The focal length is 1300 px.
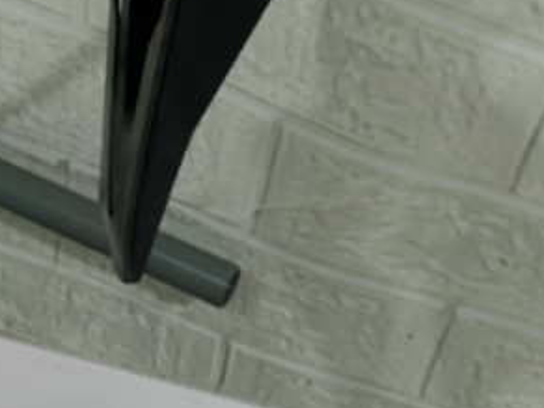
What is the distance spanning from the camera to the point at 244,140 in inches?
22.86

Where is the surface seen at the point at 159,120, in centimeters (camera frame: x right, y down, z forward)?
(-1.9, -1.4, 22.4)

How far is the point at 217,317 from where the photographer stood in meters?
0.66

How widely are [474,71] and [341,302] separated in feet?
0.52

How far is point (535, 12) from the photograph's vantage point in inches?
19.03

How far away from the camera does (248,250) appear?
24.44 inches

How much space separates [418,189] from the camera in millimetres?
559

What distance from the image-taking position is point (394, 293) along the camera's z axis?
0.61 m

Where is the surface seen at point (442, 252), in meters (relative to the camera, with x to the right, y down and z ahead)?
(0.075, 0.022, 0.583)

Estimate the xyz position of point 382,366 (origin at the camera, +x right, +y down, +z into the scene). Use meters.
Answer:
(0.055, 0.081, 0.649)

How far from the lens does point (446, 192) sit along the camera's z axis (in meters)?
0.56

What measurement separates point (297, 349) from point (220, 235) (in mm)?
77

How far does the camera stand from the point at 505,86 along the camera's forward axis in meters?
0.51

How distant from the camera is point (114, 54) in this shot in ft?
0.83
